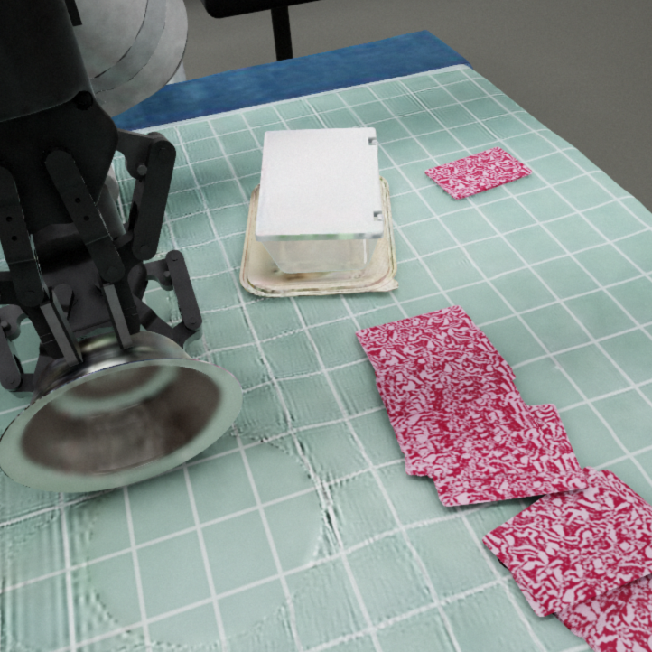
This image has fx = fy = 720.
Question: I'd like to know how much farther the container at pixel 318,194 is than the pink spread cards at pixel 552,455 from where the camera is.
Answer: 13.7 cm

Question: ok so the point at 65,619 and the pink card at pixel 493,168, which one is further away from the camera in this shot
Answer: The pink card at pixel 493,168

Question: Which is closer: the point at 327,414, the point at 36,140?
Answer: The point at 36,140

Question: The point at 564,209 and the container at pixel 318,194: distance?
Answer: 22.8 cm

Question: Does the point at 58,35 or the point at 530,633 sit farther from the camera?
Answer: The point at 530,633

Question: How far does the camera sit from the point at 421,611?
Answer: 38.6 cm

